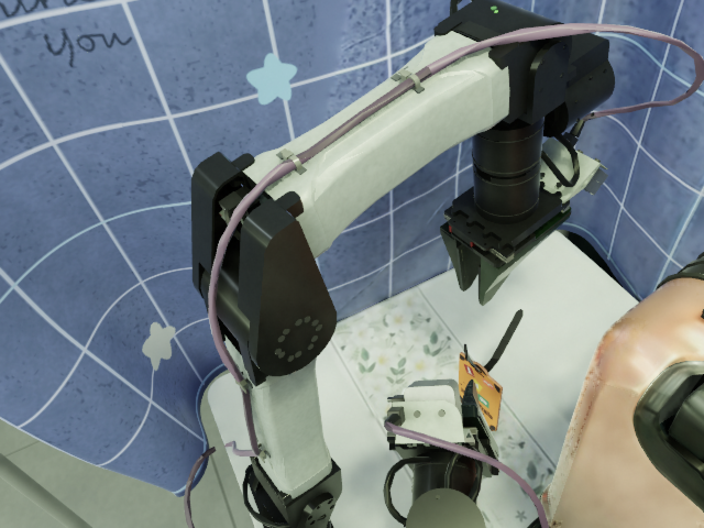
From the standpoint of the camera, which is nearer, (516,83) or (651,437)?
(651,437)

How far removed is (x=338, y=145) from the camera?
1.200 ft

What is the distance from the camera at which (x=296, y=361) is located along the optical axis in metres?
0.404

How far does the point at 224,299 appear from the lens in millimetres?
396

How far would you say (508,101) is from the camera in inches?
16.21

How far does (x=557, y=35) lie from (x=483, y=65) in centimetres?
5.2

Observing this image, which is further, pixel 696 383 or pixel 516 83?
pixel 516 83

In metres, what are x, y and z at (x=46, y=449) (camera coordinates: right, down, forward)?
(-0.838, 0.509, 1.643)

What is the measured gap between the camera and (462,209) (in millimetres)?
554

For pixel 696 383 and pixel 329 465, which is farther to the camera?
pixel 329 465

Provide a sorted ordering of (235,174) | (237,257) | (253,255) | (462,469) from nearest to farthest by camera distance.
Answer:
(253,255) < (235,174) < (237,257) < (462,469)

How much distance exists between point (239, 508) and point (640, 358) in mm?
1318

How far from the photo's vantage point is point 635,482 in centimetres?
40.1

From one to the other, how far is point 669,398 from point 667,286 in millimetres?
86

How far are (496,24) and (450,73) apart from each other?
56mm

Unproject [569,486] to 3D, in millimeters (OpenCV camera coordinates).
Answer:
(179, 184, 493)

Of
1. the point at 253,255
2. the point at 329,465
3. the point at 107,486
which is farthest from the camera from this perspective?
the point at 107,486

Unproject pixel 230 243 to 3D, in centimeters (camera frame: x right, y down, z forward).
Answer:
(-8.4, -1.4, 41.5)

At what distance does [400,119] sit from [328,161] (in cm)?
5.4

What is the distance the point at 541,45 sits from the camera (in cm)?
40.1

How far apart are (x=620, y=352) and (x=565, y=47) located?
0.676ft

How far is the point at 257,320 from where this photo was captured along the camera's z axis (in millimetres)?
358

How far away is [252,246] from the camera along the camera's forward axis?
33.8cm
